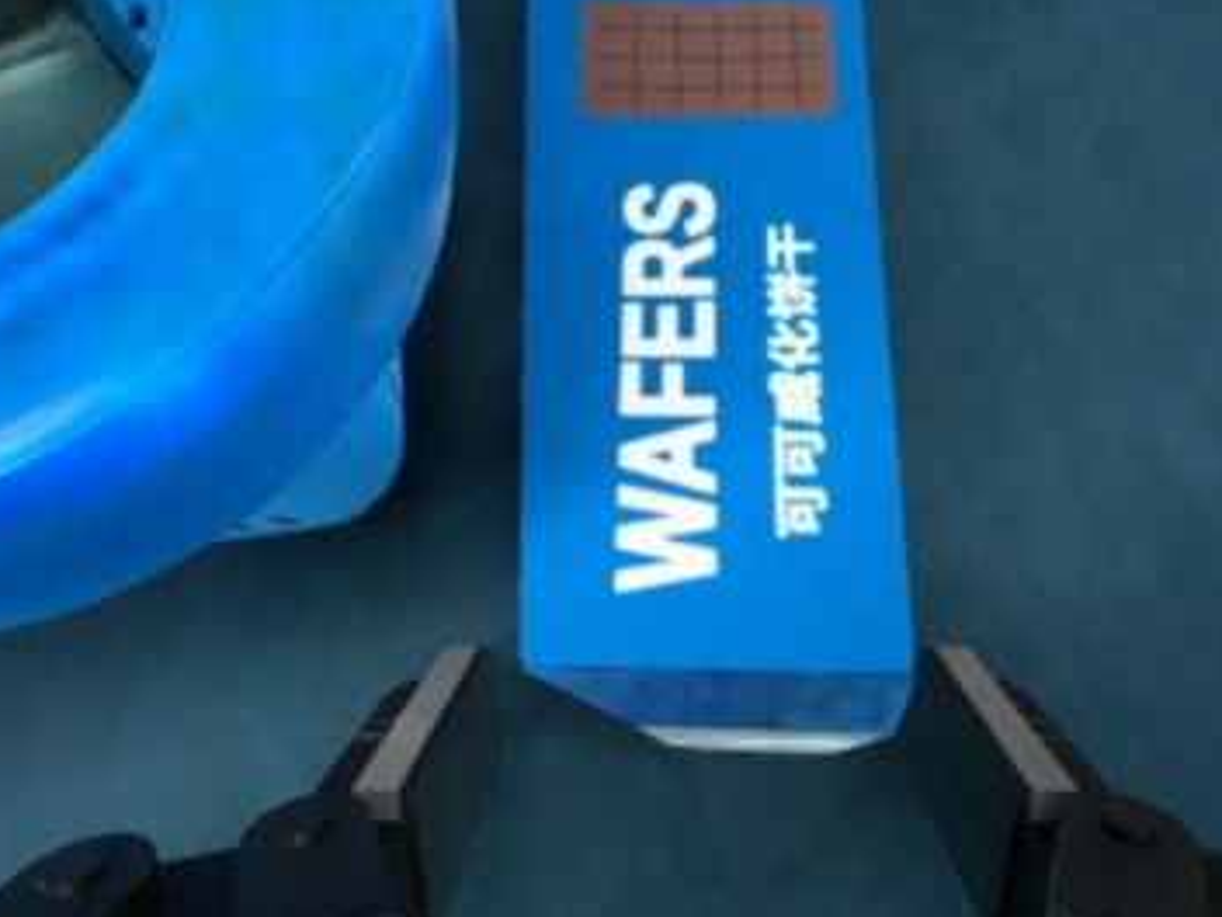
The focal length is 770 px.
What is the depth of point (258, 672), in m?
0.136
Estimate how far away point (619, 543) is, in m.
0.090
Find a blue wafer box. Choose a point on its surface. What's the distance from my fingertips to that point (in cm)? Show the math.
Where the fingertips would meet: at (705, 702), depth: about 12.1 cm
Blue wafer box: at (668, 550), depth: about 8.9 cm
Ahead = object depth - fingertip depth = 8.9 - 12.1 = -3.2 cm
Right of the fingertips: about -0.5 cm
Down from the fingertips: about -2.4 cm
Distance = sqrt(ahead^2 + right^2 + down^2) = sqrt((-3.2)^2 + (-0.5)^2 + (-2.4)^2) = 4.0 cm
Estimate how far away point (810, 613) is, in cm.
8.6
